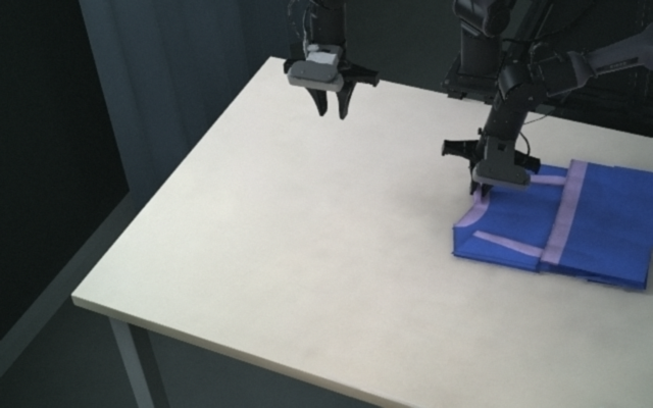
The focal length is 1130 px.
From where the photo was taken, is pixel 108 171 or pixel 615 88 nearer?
pixel 615 88

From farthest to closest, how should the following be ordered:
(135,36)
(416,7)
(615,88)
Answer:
(416,7)
(135,36)
(615,88)

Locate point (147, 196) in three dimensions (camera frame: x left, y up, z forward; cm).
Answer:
(47.6, 2.0, 299.5)

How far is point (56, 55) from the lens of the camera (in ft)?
8.72

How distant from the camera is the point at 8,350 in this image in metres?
2.71

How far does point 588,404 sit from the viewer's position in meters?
1.59

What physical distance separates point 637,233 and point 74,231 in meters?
1.58

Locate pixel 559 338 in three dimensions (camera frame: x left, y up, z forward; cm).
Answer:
(-34.7, -20.0, 168.0)

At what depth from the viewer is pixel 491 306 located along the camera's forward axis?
1.74 m

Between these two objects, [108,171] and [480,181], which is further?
[108,171]

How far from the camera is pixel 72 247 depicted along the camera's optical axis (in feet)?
9.54

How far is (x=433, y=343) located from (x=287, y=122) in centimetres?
60.4

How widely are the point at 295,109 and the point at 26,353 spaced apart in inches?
41.74

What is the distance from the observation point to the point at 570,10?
231.0 cm

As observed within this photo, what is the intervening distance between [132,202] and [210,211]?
45.09 inches

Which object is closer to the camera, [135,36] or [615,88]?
[615,88]

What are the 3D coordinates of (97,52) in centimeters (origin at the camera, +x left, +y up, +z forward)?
(54.1, 35.8, 266.3)

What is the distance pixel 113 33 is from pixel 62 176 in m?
0.39

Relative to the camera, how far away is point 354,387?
1648 millimetres

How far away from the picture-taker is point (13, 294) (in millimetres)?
2728

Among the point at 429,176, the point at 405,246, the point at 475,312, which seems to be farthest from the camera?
the point at 429,176

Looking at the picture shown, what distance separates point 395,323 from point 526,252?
0.822 ft

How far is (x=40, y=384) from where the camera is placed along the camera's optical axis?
2.68 meters
